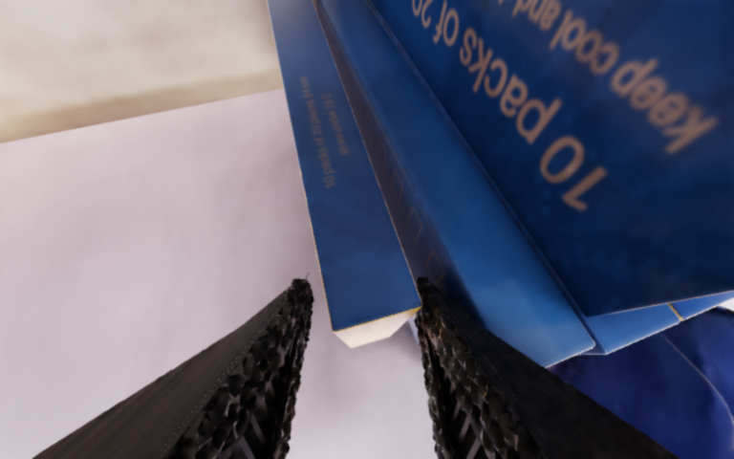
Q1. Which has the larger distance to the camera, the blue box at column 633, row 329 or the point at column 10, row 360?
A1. the point at column 10, row 360

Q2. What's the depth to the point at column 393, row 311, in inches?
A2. 2.8 inches

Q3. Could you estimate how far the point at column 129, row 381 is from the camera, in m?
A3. 0.150 metres

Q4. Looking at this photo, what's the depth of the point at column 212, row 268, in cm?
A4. 18.2 centimetres

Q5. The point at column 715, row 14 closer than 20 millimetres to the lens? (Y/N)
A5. N

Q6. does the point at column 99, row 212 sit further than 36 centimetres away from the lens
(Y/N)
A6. N

